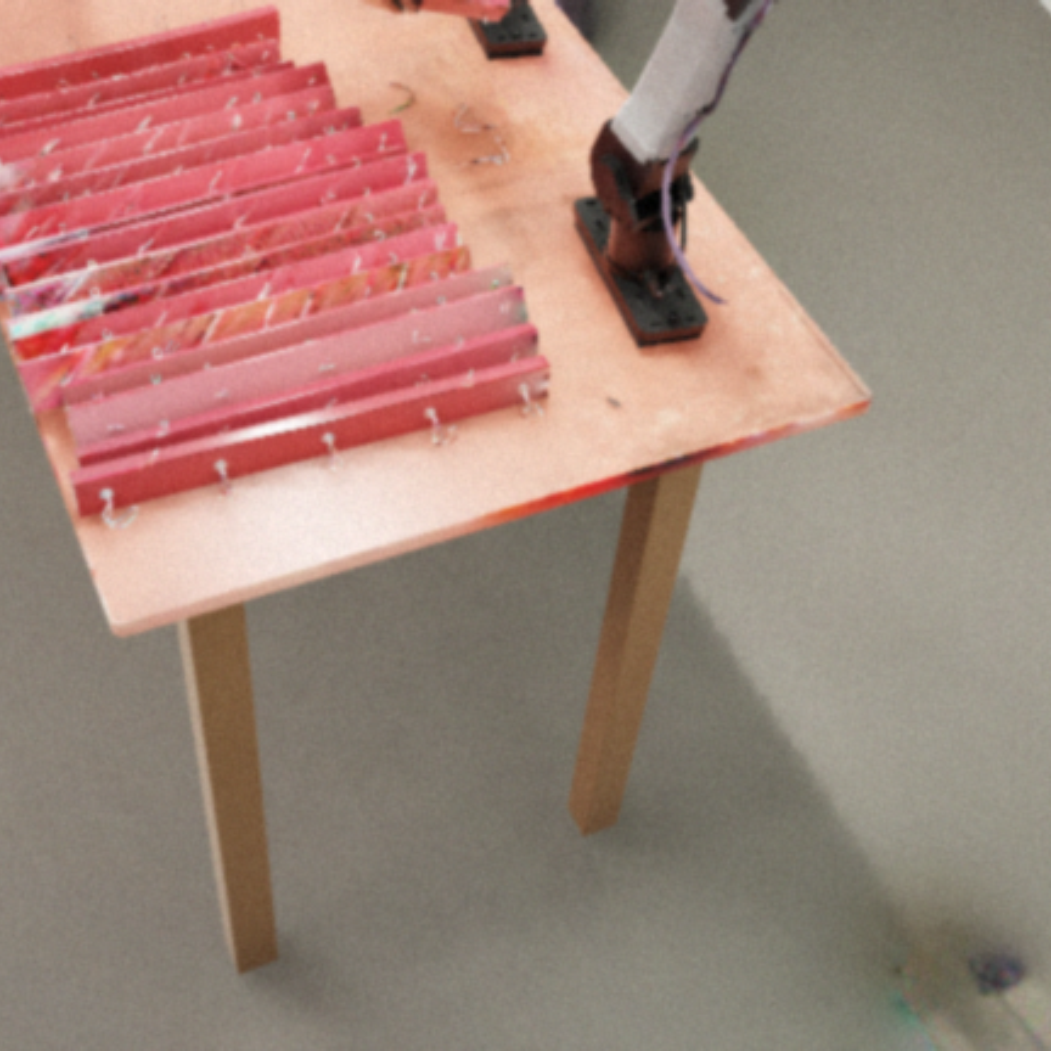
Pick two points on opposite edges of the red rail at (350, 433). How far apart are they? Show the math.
True size ≈ 40.7 cm
Opposite edges: (75, 505), (549, 383)
Size in pixels = √((549 - 75)² + (505 - 383)²) = 489 px
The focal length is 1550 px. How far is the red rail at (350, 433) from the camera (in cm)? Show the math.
Depth = focal length × true size / size in pixels = 1550 × 40.7 / 489 = 129.0 cm
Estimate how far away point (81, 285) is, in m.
1.33
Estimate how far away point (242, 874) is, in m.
1.67
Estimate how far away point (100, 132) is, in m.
1.47
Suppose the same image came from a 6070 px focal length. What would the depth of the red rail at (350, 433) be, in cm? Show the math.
Depth = focal length × true size / size in pixels = 6070 × 40.7 / 489 = 505.2 cm
